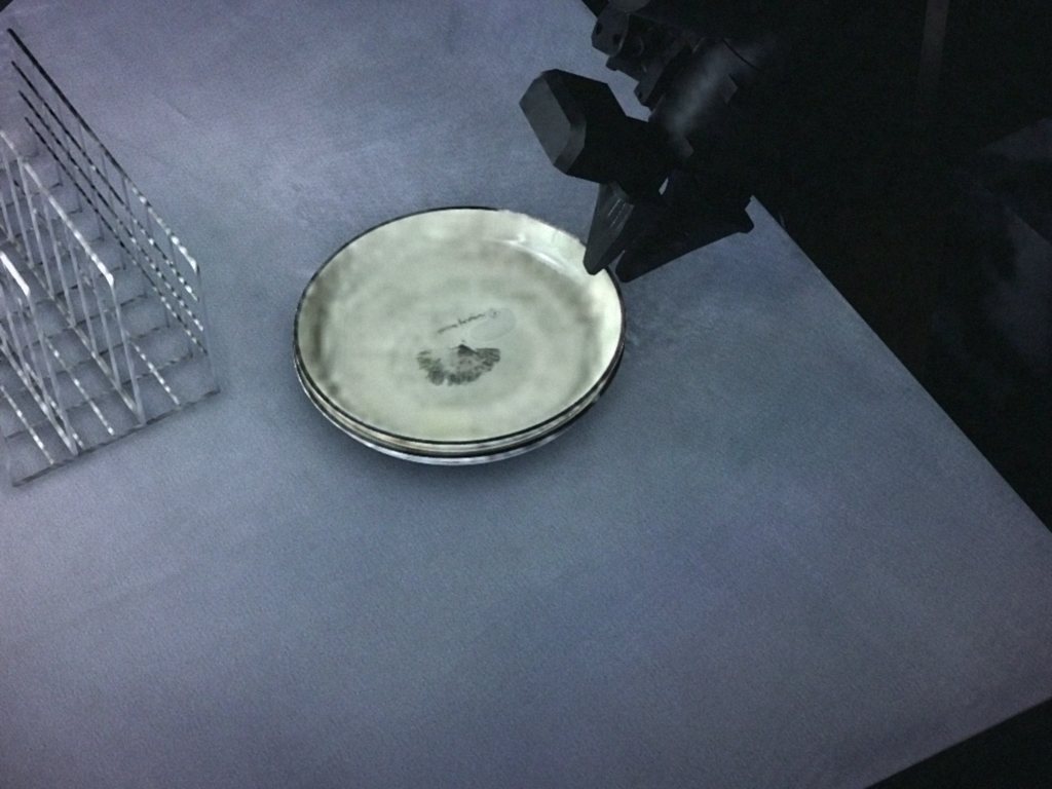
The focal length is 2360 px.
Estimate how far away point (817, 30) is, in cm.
117.0
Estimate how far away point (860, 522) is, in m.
1.219
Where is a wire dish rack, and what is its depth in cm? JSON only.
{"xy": [50, 416], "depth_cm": 127.3}
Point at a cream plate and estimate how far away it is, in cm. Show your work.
Location: (463, 359)
Endpoints: (293, 329), (625, 329)
Apparent size = 625 - 293 = 332 px
Real size ~ 17.9 cm
Distance = focal length * real size / apparent size = 2360 * 17.9 / 332 = 127.2 cm
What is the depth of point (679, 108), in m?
1.207
